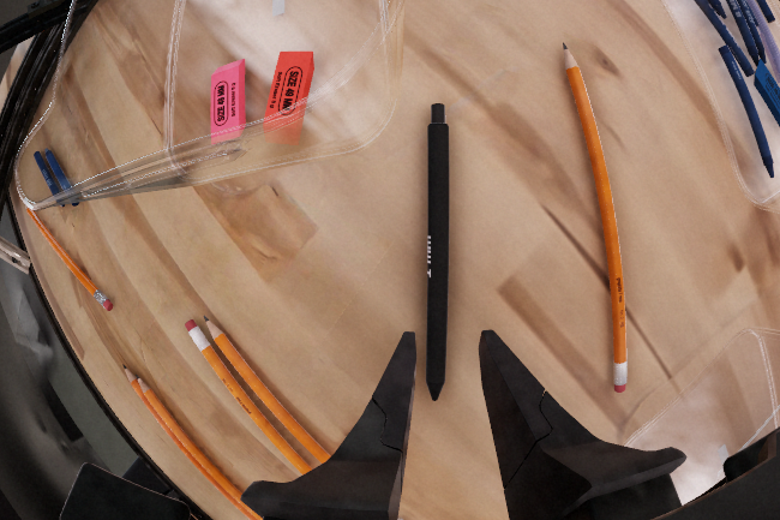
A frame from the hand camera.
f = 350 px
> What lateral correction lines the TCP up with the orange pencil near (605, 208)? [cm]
Right by 8.1 cm
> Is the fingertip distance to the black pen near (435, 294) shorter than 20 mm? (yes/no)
No
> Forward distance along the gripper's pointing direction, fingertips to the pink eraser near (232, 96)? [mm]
Approximately 90 mm
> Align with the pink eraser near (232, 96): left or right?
Left
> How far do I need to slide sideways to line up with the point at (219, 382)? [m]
Left by 0.134 m
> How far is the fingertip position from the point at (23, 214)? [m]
Approximately 0.433 m
